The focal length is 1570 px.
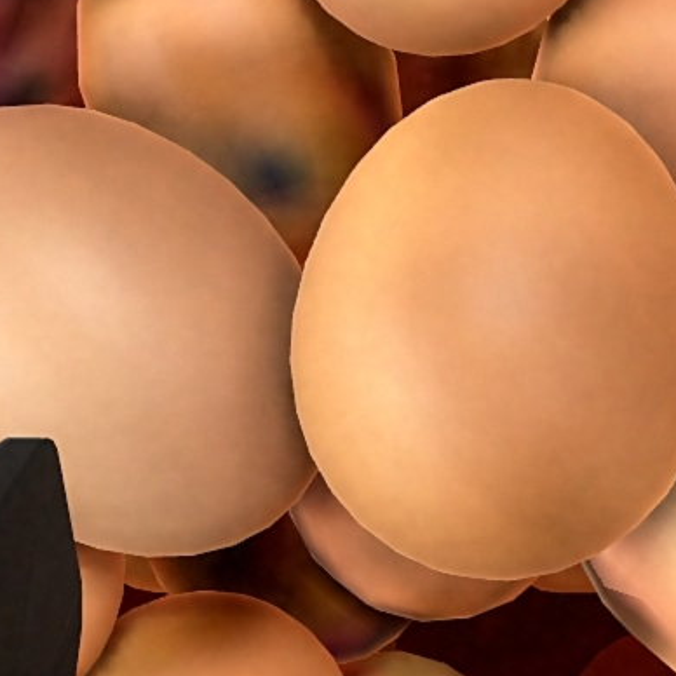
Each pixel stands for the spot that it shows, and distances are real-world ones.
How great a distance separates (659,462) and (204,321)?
0.147 ft

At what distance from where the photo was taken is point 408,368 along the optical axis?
0.134m

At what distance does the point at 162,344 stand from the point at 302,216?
3.9cm

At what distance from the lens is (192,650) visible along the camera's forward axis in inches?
7.27

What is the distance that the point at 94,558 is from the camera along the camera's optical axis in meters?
0.179

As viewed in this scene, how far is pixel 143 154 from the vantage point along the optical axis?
0.520ft

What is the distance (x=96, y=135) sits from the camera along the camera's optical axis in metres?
0.158

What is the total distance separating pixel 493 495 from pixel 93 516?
0.141 feet

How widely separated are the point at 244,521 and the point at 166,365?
0.020 m

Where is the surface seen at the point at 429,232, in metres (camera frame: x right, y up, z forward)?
(0.008, 0.009, 0.136)

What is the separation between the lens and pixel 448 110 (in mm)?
145

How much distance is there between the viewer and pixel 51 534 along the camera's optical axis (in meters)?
0.089

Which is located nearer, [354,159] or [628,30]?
[628,30]

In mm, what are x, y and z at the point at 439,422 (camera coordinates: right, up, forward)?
(9, -7, 133)

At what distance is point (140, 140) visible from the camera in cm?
16.1

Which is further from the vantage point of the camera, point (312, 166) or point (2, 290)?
point (312, 166)

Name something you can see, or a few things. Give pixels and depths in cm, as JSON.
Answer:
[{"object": "brown egg", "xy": [554, 366], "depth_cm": 13.2}]
